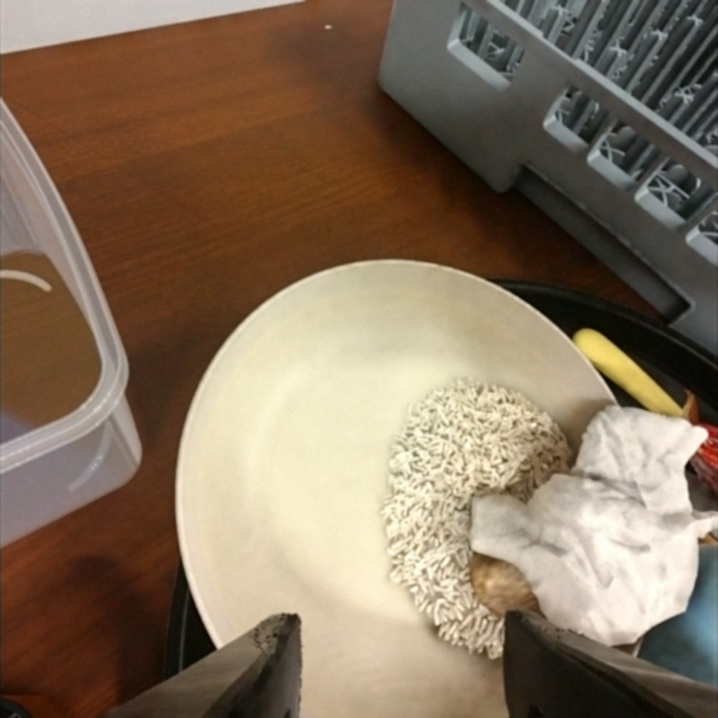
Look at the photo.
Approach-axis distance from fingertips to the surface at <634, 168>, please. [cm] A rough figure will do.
About 28 centimeters

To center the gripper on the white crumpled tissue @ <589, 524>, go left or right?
Right

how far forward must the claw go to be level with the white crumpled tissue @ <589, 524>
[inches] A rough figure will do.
About 4 inches

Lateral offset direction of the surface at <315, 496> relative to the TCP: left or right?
Left

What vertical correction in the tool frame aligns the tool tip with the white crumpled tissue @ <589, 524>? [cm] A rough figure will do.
2 centimeters down

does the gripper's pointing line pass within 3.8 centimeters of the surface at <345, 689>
No

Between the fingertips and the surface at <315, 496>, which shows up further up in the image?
The surface at <315, 496>

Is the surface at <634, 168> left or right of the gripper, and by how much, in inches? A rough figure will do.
8 inches to the right

